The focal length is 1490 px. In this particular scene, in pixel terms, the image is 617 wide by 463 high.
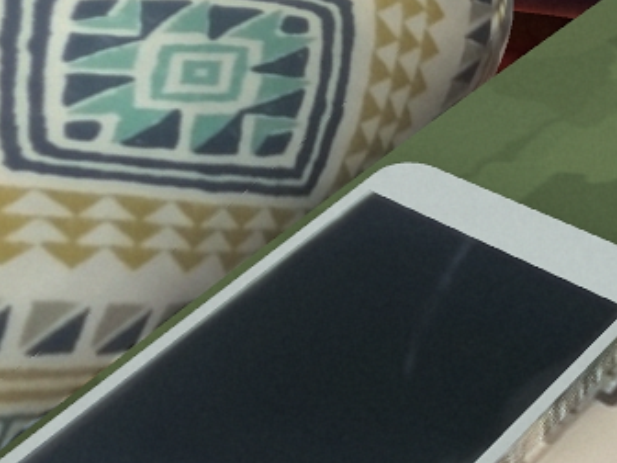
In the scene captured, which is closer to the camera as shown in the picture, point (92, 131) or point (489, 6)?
point (92, 131)

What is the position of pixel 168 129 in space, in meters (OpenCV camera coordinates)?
(-0.044, -0.032, 0.472)

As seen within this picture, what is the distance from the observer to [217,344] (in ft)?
0.94

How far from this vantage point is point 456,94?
0.56 m

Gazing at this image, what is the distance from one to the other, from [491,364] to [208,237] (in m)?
0.19

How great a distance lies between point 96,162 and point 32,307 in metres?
0.06

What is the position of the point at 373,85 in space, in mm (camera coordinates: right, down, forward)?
(23, -51, 519)

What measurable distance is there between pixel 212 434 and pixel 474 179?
9.9cm

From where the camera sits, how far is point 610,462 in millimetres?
262

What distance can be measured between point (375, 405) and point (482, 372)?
0.071ft

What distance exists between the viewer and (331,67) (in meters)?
0.51

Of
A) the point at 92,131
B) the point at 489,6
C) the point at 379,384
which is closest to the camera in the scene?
the point at 379,384

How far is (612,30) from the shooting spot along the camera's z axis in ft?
1.26

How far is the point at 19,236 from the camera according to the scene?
43.1 centimetres

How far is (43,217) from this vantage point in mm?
437

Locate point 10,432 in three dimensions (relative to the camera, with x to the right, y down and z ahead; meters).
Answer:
(-0.081, 0.055, 0.405)

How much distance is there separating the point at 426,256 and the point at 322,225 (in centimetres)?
2.4

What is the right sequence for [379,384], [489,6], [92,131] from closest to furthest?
[379,384] < [92,131] < [489,6]

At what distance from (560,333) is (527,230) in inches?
1.28

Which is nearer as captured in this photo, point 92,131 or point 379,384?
point 379,384

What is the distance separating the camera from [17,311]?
1.369 feet

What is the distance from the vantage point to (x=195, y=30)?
1.657ft
